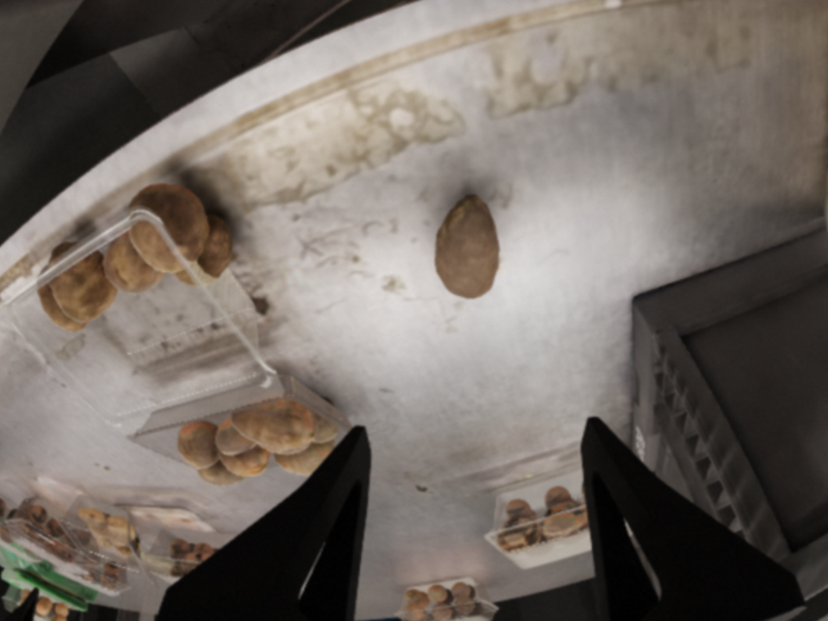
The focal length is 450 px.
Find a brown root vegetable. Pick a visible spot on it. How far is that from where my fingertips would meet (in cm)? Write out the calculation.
Where the fingertips would meet: at (475, 437), depth ≈ 12.6 cm
Brown root vegetable: at (467, 242), depth ≈ 21.7 cm
Forward = object depth − fingertip depth = 21.7 − 12.6 = 9.1 cm
Right of the fingertips ≈ -0.3 cm
Down from the fingertips ≈ -6.4 cm
Distance = √(forward² + right² + down²) = √(9.1² + (-0.3)² + (-6.4)²) = 11.1 cm
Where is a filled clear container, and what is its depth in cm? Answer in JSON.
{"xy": [36, 517], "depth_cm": 38.7}
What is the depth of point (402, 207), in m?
0.24
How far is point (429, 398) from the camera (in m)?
0.34
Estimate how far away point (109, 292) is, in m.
0.21
